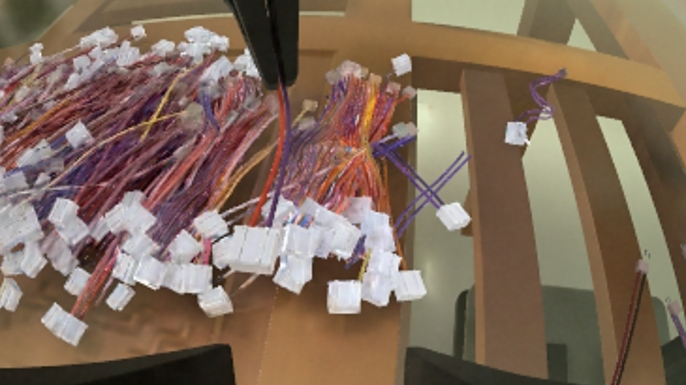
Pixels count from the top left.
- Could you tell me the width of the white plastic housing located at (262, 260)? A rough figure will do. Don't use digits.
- one centimetre
